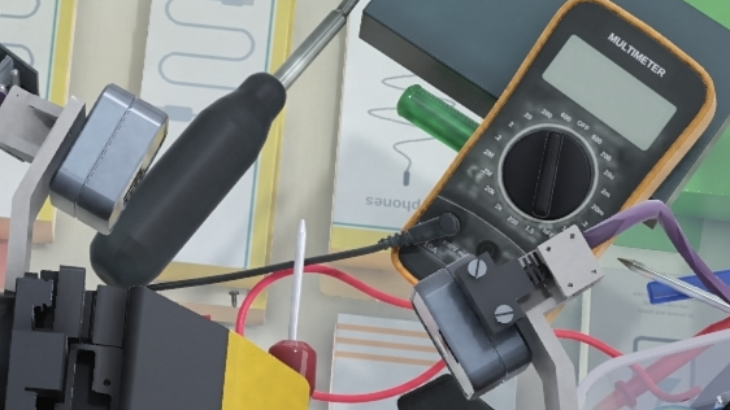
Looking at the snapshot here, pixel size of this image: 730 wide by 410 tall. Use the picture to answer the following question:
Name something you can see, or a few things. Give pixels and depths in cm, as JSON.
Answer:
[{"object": "green screwdriver", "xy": [460, 130], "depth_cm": 149.3}, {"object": "black tool handle", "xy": [198, 186], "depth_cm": 145.6}]

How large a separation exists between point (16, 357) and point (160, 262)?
0.313 meters

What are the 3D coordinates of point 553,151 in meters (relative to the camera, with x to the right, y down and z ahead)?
(0.076, -0.022, 1.440)

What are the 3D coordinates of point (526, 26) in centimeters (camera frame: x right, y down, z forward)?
(6.8, -7.5, 149.9)

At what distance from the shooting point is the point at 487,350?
1.189m

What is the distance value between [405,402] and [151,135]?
1.005 feet

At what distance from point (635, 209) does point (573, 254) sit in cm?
3.7

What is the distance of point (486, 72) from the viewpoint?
4.889 feet

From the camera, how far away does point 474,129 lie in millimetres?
1493

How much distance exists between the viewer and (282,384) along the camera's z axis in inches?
46.21

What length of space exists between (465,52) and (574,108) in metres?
0.066

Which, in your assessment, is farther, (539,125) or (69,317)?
(539,125)

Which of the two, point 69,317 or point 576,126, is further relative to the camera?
point 576,126

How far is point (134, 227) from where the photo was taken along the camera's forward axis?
144.5cm

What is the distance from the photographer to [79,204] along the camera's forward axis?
46.32 inches

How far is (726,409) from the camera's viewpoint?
4.008 ft

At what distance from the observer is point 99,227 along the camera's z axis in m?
1.197
